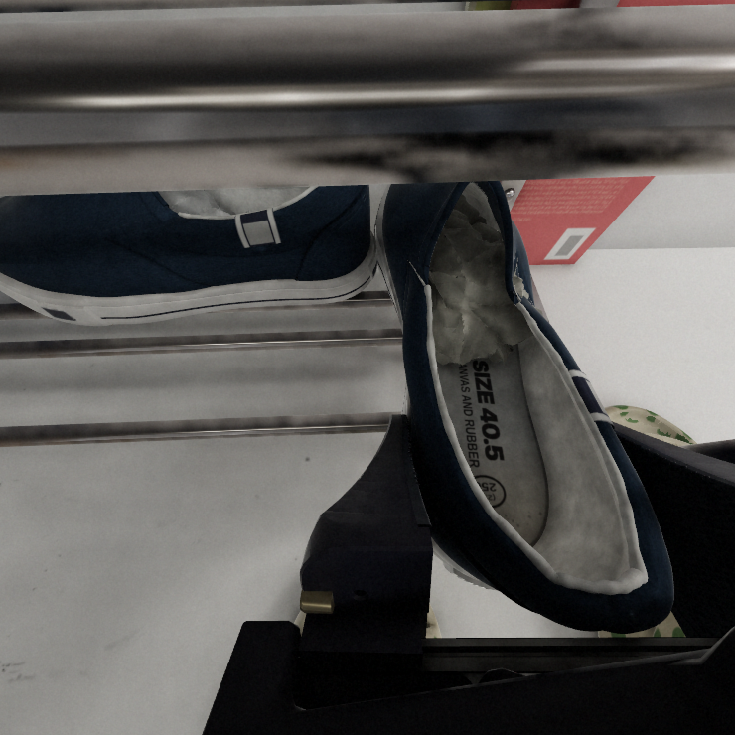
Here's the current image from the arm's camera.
> In this photo, does point 148,300 lie less than 38 cm from the point the shot was taken from?
(1) Yes (2) No
1
> At what distance from the camera does point 445,333 appear?
(1) 7.3 cm (2) 12.2 cm
2
> Tell me the distance between point 192,378 and point 379,82.
(1) 264.0 cm (2) 28.0 cm (3) 59.2 cm (4) 125.0 cm
2
> I'd like to know which is nearer the camera: point 551,354 or point 19,691.
(1) point 551,354 (2) point 19,691
1
> how far away is point 192,378 from the camera in this shot
(1) 52.4 cm (2) 24.3 cm
2
> Give me the range from the camera to point 534,476.
(1) 63.5 cm (2) 35.4 cm (3) 19.7 cm (4) 11.0 cm
4
